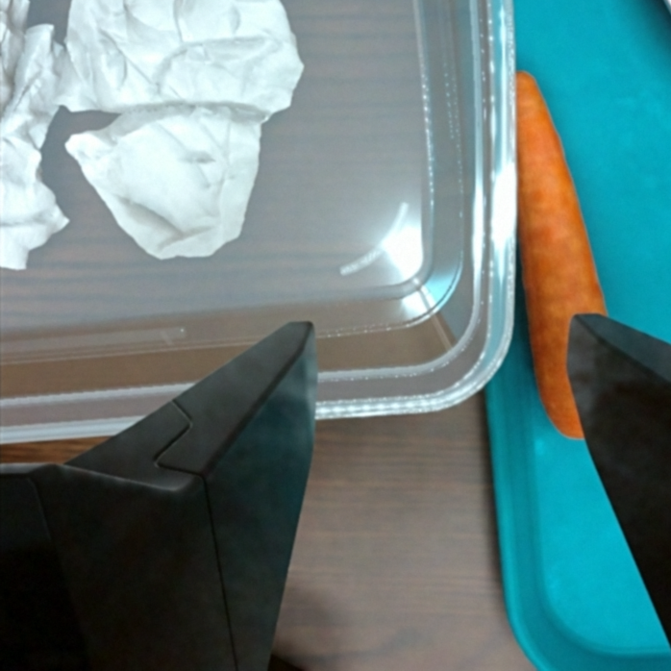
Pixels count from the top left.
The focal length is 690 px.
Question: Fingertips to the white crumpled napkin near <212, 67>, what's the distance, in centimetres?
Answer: 14.7

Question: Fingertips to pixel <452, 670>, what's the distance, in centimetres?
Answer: 23.4

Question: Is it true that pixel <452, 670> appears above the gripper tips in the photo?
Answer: no

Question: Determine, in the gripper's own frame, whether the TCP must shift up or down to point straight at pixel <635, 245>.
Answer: down

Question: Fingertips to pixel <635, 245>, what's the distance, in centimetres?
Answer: 17.1

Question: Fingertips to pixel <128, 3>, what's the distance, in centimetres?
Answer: 16.0

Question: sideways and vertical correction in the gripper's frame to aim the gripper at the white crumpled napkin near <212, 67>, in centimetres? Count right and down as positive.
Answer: -6.2, -3.0

